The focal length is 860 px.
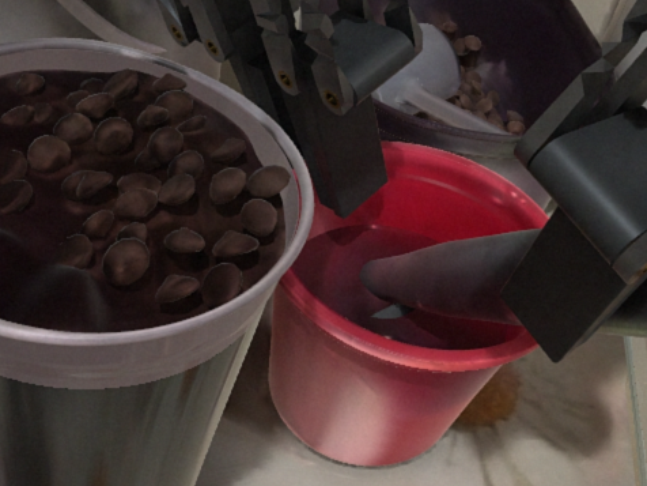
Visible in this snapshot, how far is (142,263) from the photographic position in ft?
0.566

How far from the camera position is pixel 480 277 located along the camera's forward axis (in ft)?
0.800

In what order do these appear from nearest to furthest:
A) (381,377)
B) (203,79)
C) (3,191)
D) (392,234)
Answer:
1. (3,191)
2. (203,79)
3. (381,377)
4. (392,234)

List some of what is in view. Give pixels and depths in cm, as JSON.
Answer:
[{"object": "acai cup", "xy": [110, 300], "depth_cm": 17.4}]

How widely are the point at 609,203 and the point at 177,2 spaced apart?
6.66 inches

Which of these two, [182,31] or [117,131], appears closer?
[117,131]

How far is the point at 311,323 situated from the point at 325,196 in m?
0.052

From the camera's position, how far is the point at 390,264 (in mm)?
290

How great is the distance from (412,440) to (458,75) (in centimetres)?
21.7

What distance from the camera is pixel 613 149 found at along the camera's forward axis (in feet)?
0.521

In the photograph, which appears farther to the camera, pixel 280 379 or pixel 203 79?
pixel 280 379

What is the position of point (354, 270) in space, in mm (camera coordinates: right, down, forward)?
(11, 10, 306)

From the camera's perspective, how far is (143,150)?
0.644 feet

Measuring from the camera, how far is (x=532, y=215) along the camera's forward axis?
0.295m

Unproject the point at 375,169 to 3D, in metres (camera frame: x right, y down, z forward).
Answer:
(0.018, -0.025, 0.291)

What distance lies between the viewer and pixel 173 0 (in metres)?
0.271

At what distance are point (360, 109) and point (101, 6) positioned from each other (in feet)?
0.384

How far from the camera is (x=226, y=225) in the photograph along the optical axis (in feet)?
0.624
